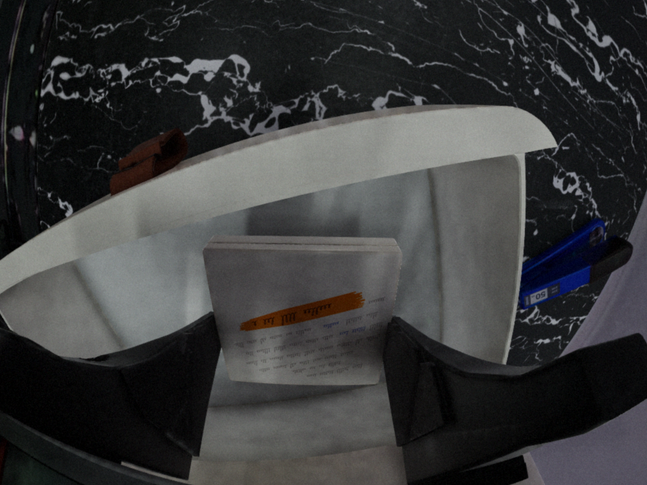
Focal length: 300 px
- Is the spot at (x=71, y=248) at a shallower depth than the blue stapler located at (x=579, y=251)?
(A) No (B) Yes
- B
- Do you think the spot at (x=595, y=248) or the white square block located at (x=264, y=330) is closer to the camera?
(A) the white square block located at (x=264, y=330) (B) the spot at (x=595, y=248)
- A
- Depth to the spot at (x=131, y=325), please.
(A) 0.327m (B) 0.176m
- B
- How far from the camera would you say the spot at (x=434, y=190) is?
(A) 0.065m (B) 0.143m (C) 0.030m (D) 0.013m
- B
